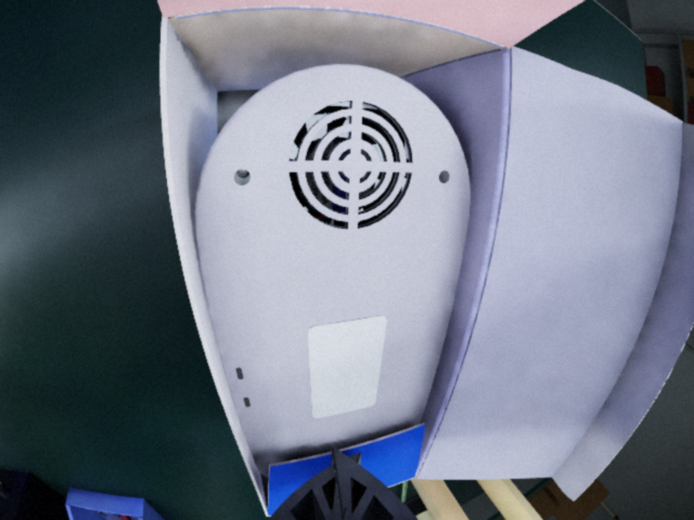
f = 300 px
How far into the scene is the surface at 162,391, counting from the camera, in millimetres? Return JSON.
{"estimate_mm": 167}
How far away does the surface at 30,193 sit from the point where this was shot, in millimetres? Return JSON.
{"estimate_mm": 96}
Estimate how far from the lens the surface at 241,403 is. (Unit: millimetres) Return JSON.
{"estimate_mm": 77}
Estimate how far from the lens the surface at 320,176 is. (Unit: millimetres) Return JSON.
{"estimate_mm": 60}
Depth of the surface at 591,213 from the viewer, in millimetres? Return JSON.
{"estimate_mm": 64}
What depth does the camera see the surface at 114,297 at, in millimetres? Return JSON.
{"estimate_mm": 135}
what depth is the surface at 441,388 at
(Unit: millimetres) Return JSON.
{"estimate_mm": 96}
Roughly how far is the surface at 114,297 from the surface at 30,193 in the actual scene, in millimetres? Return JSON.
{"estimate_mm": 82}
